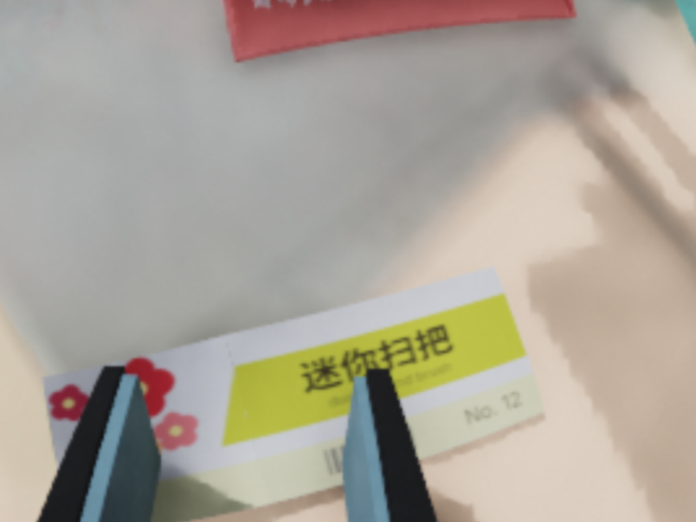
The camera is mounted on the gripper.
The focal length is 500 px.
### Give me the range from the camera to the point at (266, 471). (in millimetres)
104 mm

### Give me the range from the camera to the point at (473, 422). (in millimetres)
115 mm

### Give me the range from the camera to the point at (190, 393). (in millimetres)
108 mm

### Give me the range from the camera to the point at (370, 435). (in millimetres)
81 mm

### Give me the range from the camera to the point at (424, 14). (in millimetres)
163 mm

